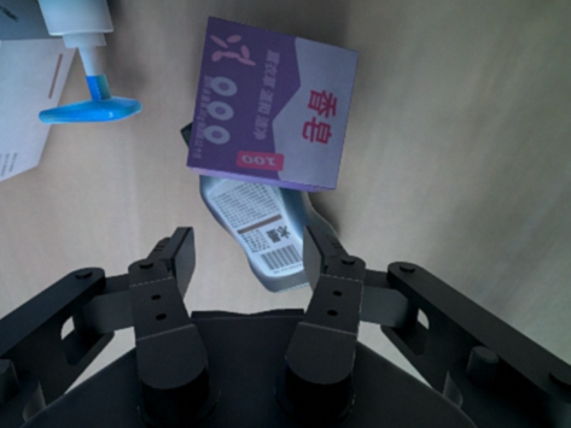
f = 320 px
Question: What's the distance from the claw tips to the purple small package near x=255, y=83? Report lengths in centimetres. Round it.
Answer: 8cm

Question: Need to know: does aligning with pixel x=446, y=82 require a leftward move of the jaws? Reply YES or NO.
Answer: NO

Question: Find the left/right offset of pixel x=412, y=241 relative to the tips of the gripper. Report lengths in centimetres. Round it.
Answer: 11cm right

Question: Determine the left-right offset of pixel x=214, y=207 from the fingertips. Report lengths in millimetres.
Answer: 23mm left

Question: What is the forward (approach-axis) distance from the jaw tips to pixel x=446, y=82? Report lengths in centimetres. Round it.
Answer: 4cm

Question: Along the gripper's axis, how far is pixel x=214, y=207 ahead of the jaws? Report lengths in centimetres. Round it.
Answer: 6cm

